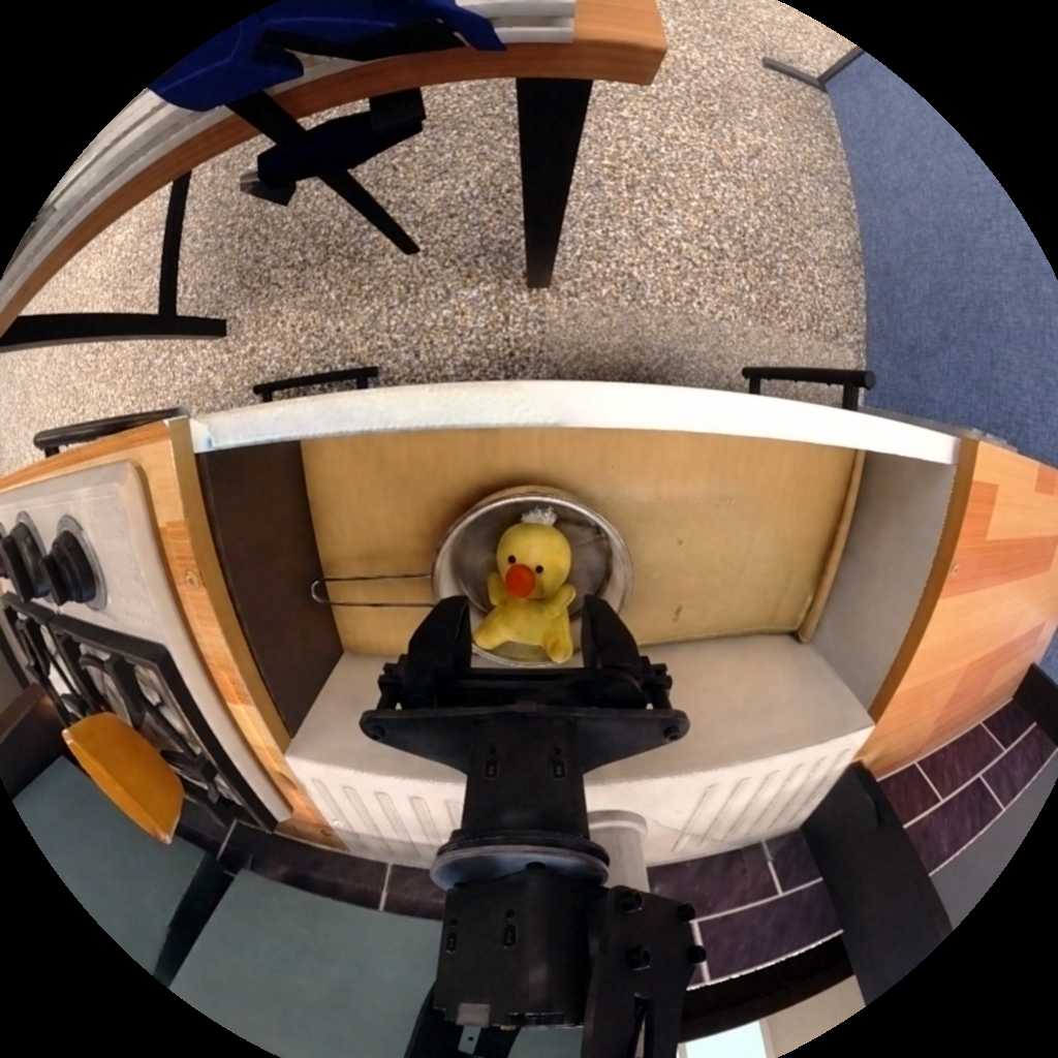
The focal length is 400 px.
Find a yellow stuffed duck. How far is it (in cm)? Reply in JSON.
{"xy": [539, 557], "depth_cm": 18.1}
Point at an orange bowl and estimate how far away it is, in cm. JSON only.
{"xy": [156, 778], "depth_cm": 10.7}
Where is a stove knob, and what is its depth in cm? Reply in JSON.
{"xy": [81, 584], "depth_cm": 9.6}
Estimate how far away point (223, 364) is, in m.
0.562
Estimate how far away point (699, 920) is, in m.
0.145
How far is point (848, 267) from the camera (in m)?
0.481
